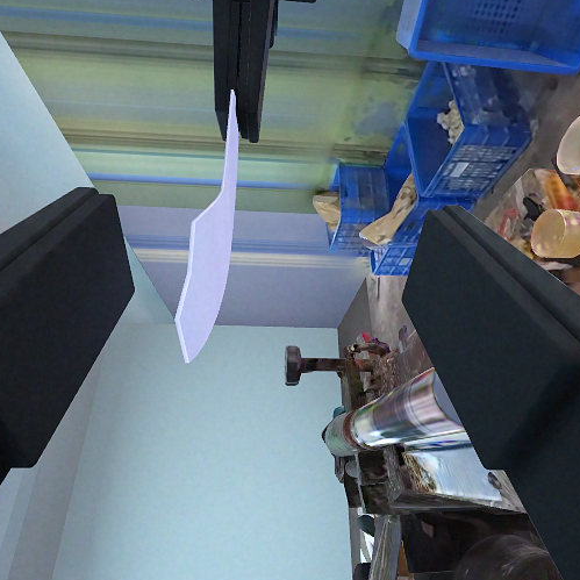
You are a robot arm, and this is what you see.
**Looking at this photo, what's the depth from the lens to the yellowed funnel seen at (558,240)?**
Its depth is about 728 mm.

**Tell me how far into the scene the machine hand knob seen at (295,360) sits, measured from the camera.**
Its depth is about 372 mm.

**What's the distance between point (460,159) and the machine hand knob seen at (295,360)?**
Just about 1498 mm.

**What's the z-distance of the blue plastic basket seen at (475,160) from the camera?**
It's 1533 mm away.

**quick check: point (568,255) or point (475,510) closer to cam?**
Point (475,510), by the look of it.

